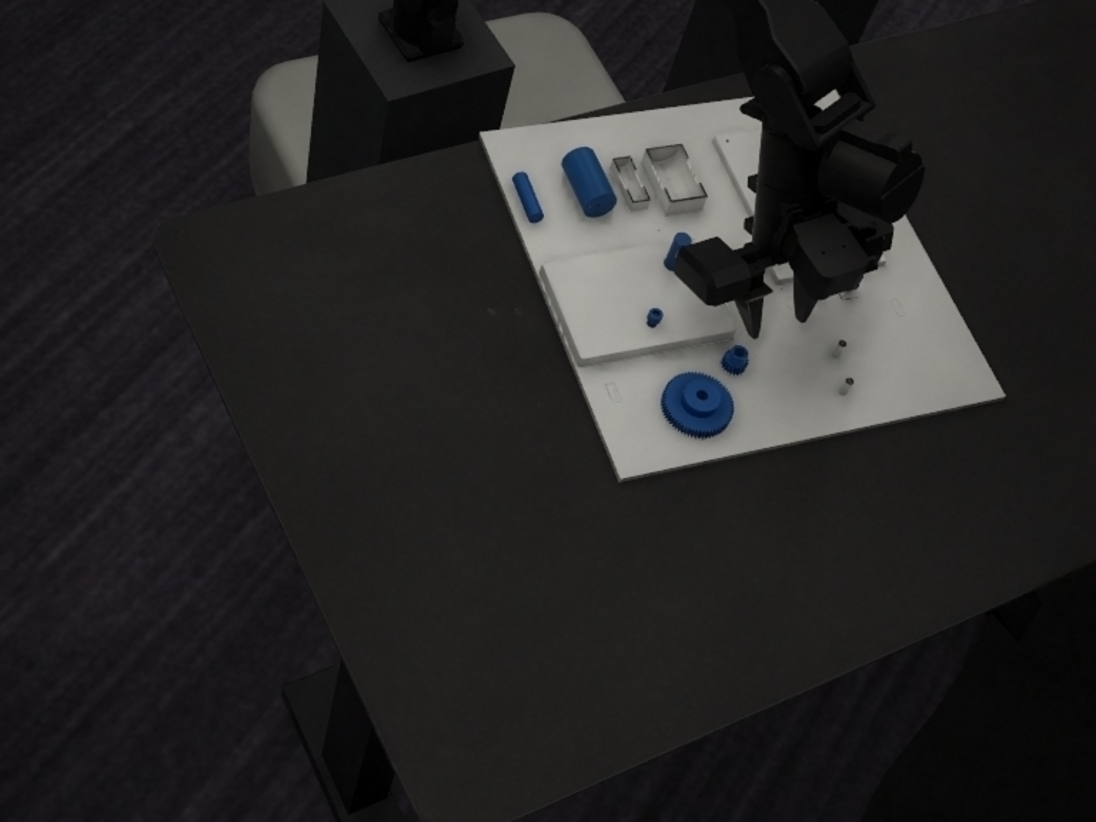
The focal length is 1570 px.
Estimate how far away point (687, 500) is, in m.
1.30
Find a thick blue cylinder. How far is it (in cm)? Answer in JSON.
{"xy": [584, 183], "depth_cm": 142.3}
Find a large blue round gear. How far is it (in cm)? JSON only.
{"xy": [712, 407], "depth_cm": 132.6}
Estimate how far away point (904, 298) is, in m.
1.46
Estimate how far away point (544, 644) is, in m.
1.21
